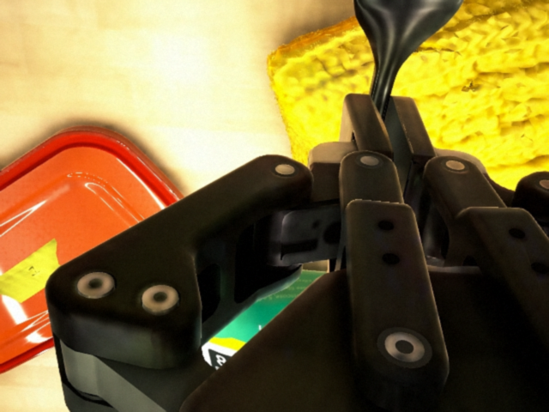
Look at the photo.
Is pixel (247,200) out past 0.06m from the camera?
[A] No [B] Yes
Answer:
[B] Yes
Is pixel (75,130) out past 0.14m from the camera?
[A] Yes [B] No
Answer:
[A] Yes
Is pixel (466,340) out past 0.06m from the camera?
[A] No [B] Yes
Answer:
[B] Yes
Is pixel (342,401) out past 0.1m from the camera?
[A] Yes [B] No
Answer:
[B] No
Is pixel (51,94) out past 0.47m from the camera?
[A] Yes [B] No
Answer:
[B] No
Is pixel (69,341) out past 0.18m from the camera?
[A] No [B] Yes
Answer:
[A] No
